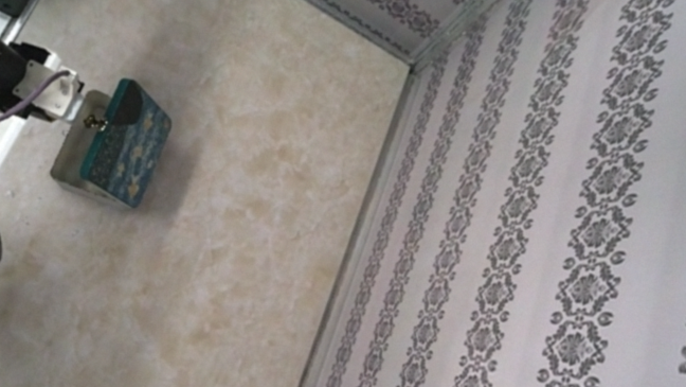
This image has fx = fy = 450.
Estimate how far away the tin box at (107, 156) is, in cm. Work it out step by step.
True span ≈ 21.5 cm
Opposite edges: (90, 199), (137, 83)
Span in pixels = √((137 - 90)² + (199 - 83)²) = 125 px
Distance from the camera = focal length × true span / span in pixels = 450 × 21.5 / 125 = 77.4 cm
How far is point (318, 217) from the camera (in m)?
0.974
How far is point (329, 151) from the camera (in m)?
0.999
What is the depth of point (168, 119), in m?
0.796
